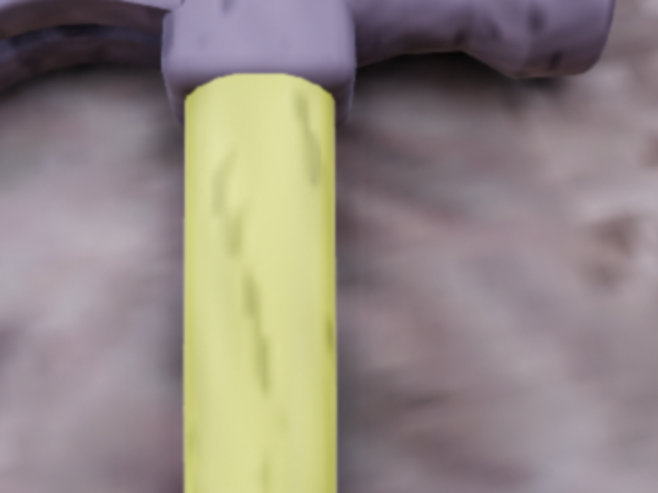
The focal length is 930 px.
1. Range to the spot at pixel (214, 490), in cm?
Looking through the camera, the spot at pixel (214, 490) is about 11.3 cm away.
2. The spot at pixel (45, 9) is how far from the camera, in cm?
The range from the camera to the spot at pixel (45, 9) is 13.5 cm.
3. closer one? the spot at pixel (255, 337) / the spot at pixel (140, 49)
In the comparison between the spot at pixel (255, 337) and the spot at pixel (140, 49), the closer to the camera is the spot at pixel (255, 337).
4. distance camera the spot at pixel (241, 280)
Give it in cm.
Relative to the camera, the spot at pixel (241, 280) sits at a depth of 12.1 cm.
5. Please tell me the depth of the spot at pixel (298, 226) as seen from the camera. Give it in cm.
The depth of the spot at pixel (298, 226) is 12.4 cm.
